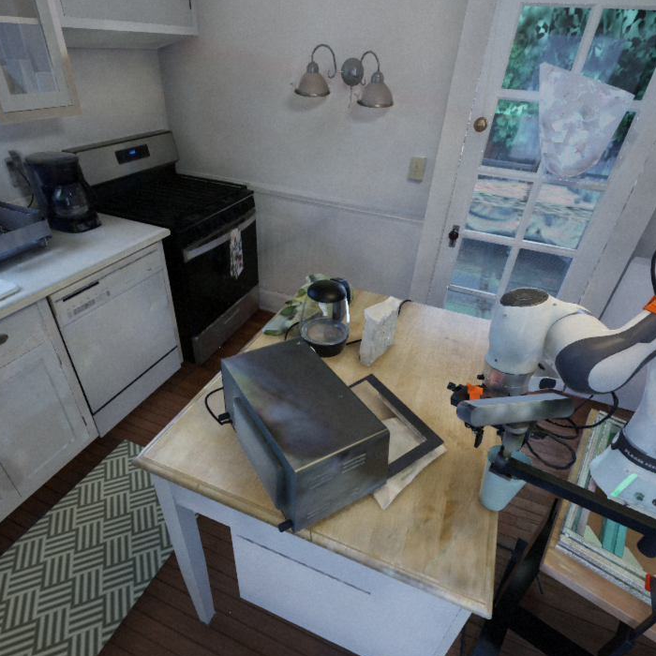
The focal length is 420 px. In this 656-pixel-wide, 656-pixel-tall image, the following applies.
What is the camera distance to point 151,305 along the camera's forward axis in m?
2.13

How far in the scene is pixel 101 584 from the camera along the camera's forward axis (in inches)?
59.90

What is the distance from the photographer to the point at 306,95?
2154 mm

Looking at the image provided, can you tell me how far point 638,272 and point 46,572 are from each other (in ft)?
9.82

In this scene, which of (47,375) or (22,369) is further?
(47,375)

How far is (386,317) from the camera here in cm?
118.3

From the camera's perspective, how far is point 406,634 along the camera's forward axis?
0.92m

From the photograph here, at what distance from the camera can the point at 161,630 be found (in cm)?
141.9

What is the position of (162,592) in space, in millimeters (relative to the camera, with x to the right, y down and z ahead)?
(-619, 990, 1518)

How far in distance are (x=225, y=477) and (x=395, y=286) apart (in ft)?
6.61

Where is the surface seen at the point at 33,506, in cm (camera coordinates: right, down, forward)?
(-128.0, 77.5, 176.5)

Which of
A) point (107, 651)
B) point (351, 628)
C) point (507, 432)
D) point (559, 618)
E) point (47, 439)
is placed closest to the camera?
point (507, 432)

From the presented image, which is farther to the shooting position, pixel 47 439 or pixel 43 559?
pixel 47 439

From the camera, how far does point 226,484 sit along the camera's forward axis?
0.90m

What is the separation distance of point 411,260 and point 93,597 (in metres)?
2.25

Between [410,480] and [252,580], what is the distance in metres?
0.52

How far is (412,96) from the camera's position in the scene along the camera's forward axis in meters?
2.15
